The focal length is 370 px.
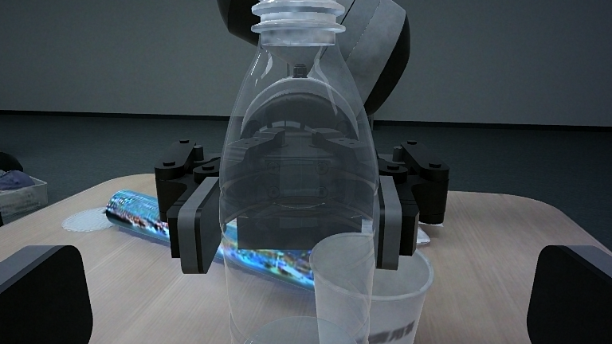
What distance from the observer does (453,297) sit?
0.318 metres

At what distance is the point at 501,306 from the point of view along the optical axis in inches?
12.07

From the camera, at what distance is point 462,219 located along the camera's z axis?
47.7 cm

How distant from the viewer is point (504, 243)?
0.414m

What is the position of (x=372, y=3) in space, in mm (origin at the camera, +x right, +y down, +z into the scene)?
(55, -139, 307)

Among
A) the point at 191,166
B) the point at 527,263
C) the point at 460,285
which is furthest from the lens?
the point at 527,263

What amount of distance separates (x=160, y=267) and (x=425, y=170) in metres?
0.297

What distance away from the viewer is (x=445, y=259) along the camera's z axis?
0.378m

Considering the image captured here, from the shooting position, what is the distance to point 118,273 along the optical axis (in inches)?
13.87

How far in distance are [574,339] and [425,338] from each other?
234mm

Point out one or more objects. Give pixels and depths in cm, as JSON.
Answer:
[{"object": "white round disc", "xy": [92, 216], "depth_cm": 47.9}]

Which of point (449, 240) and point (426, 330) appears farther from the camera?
point (449, 240)

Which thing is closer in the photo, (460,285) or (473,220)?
(460,285)

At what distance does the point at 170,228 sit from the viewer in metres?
0.117

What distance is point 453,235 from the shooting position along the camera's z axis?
0.433 meters

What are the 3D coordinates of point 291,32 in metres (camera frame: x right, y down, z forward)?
(-0.005, -0.043, 0.115)

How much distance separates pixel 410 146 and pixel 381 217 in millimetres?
92
